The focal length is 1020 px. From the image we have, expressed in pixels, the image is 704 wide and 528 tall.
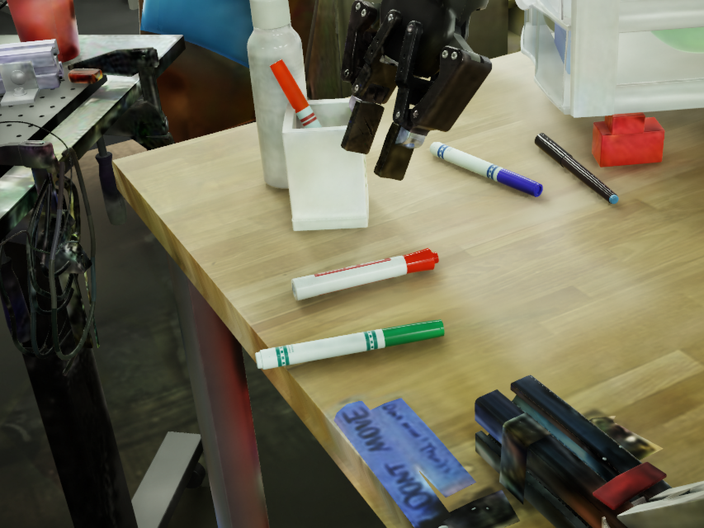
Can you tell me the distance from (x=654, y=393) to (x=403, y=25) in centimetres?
30.0

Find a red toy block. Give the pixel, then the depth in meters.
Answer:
(647, 144), 0.959 meters

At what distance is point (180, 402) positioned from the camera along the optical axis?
75.96 inches

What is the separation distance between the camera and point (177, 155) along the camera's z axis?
1.063 meters

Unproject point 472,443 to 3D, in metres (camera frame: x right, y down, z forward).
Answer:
(0.077, 0.115, 0.651)

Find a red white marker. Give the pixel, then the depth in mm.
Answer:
(385, 267), 814 mm

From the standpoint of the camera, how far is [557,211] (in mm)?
903

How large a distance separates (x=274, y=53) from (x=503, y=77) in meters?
0.373

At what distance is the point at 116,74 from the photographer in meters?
1.193

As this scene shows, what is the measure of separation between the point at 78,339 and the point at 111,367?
3.259 ft

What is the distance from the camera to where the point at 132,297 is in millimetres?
2261

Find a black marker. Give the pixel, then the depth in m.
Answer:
(597,188), 0.918 m

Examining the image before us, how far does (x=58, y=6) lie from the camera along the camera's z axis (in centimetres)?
124.3

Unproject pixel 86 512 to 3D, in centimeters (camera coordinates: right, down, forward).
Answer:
(-35.6, 33.3, 136.8)

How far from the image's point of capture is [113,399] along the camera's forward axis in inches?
76.78

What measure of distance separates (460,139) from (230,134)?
0.248m

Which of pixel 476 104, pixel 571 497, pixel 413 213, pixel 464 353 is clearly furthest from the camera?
pixel 476 104

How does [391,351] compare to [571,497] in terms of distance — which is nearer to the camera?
[571,497]

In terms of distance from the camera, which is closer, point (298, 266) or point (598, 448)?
point (598, 448)

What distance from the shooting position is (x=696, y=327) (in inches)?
29.16
